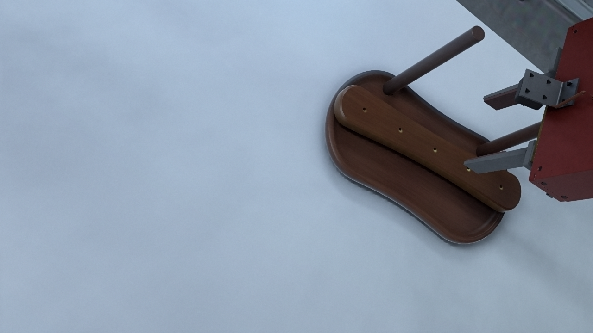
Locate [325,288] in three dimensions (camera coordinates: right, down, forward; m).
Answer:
(0.030, 0.126, 0.785)

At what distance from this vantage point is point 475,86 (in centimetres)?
92.3

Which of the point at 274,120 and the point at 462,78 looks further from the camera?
the point at 462,78

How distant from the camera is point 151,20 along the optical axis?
77.4cm

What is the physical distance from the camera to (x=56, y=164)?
27.75 inches

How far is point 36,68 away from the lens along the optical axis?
71.7cm

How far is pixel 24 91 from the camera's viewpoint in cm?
70.8

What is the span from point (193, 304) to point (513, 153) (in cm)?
33.3

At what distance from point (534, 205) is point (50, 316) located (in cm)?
57.0

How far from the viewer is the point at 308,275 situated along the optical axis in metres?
0.781

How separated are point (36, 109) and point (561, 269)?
623 millimetres

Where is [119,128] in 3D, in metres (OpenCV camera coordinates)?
(-0.171, -0.037, 0.736)

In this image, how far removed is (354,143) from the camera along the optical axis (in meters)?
0.822

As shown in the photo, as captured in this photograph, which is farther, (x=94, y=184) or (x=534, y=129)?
(x=534, y=129)

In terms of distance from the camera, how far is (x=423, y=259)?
0.840 metres

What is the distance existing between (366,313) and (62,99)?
14.80 inches

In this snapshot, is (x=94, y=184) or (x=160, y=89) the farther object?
(x=160, y=89)
